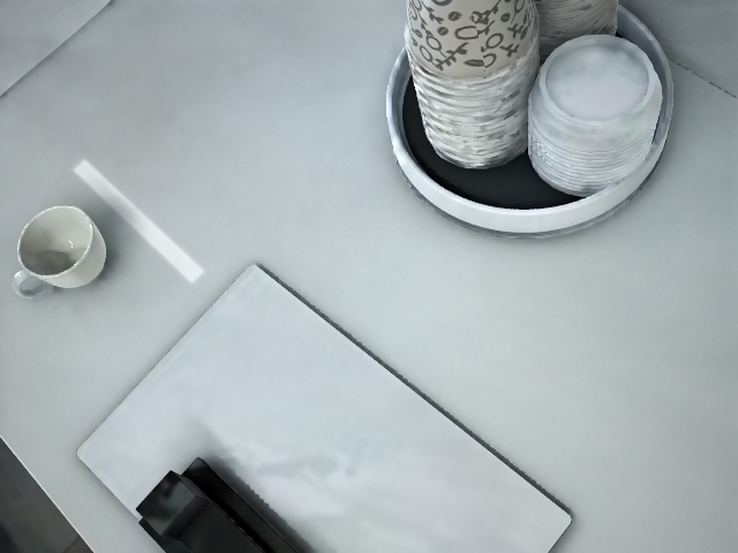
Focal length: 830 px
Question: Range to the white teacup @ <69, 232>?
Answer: about 0.687 m

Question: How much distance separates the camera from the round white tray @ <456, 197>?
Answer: about 0.616 m

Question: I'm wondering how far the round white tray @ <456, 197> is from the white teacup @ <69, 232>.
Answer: about 0.321 m

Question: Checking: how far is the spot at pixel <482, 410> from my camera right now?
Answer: about 0.588 m

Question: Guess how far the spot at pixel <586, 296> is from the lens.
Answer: about 0.609 m

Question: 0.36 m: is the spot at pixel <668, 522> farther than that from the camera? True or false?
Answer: true

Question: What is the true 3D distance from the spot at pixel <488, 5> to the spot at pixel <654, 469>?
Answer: about 0.320 m

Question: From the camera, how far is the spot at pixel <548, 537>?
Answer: about 0.542 m

